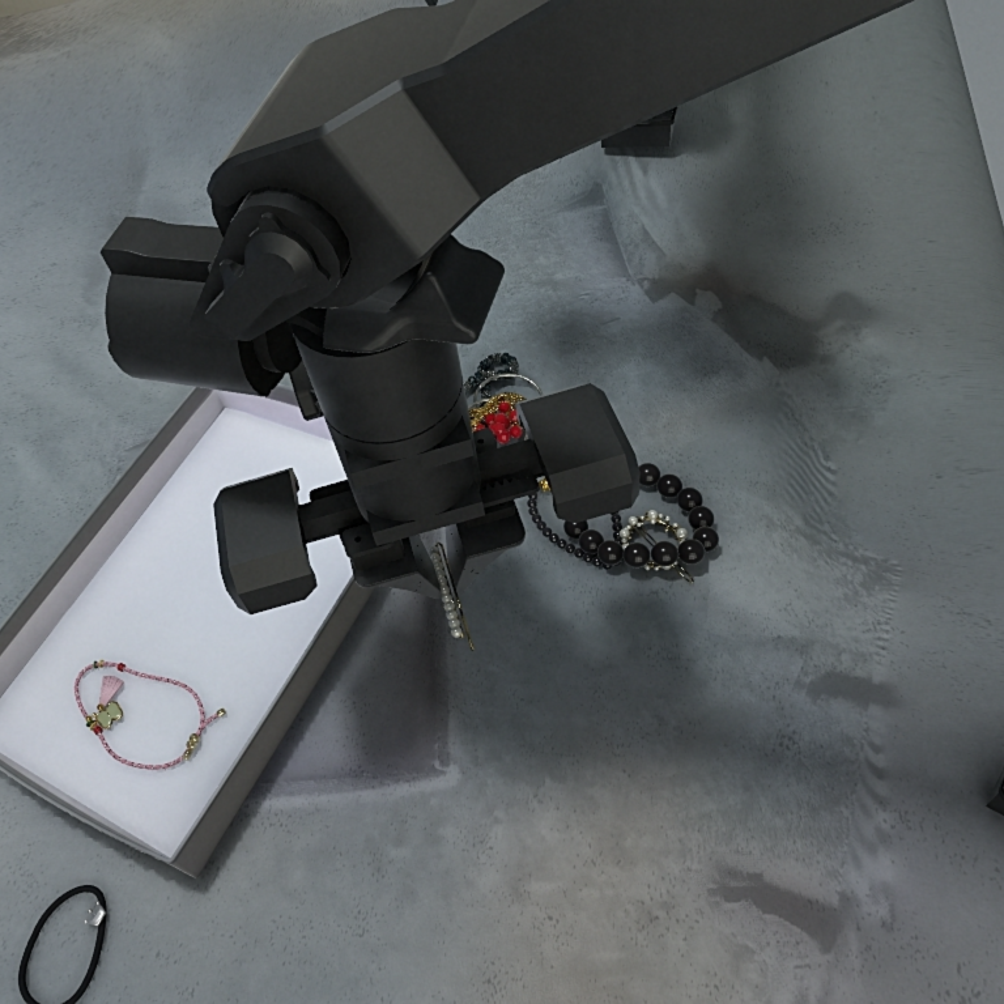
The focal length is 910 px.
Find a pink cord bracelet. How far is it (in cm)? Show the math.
Pixel: (103, 717)
Edges: (128, 765), (157, 676)
Size in pixels = √((157 − 128)² + (765 − 676)²) = 94 px
Actual size ≈ 5.8 cm
Depth = focal length × actual size ÷ size in pixels = 910 × 5.8 ÷ 94 = 56.1 cm
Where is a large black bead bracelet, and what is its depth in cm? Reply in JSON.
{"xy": [697, 520], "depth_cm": 55.1}
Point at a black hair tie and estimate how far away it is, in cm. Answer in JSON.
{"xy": [97, 915], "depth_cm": 49.4}
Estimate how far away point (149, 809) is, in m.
0.526
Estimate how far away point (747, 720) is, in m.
0.487
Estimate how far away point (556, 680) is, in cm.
52.4
